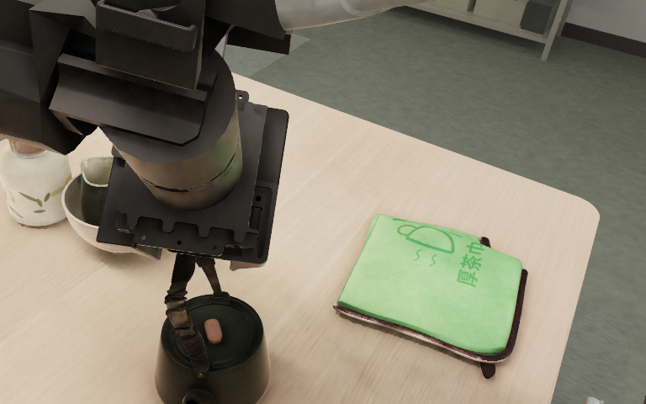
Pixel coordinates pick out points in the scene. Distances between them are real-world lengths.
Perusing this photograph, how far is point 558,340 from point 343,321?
0.695 ft

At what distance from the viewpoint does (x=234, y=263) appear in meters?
0.36

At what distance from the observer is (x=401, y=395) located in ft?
1.66

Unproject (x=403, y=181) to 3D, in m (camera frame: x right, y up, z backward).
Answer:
(0.104, 0.027, -0.765)

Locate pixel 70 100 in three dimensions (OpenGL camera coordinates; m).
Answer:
(-0.098, 0.039, -0.229)

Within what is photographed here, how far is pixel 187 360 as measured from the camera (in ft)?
1.44

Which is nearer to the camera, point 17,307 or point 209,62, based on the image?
point 209,62

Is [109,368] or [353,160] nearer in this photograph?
[109,368]

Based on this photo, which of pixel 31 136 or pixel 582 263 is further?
pixel 582 263

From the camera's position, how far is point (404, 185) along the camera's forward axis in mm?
758

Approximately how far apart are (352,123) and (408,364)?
1.416ft

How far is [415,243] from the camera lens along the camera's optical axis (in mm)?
645

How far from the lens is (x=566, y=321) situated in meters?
0.60

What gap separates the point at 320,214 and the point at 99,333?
278 millimetres

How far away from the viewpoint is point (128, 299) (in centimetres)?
55.9

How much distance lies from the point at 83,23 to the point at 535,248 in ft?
1.93

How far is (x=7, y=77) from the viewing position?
22.9 centimetres
